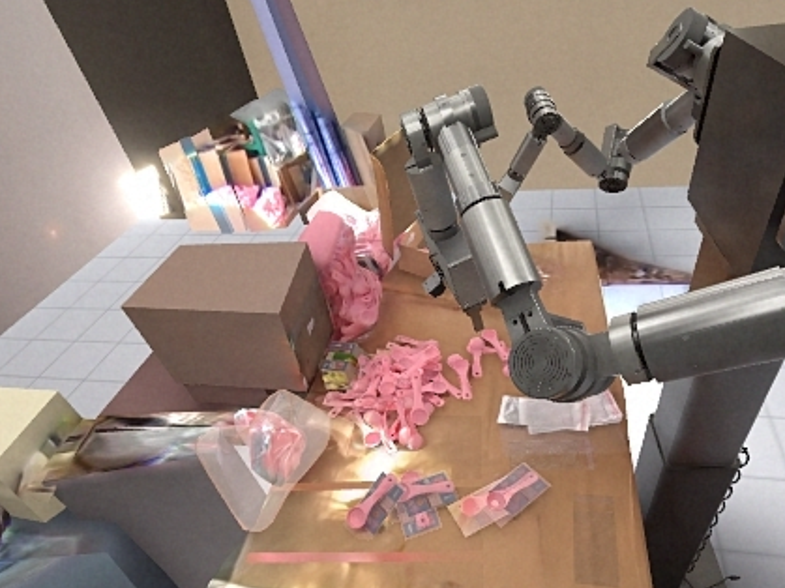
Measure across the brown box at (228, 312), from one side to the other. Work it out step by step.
True size: about 30.5 cm
Edge pixels: (228, 243), (228, 385)
Size in pixels = 385 - 243 = 142 px
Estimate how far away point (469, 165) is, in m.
0.563
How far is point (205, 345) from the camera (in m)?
1.013
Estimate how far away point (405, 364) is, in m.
1.132
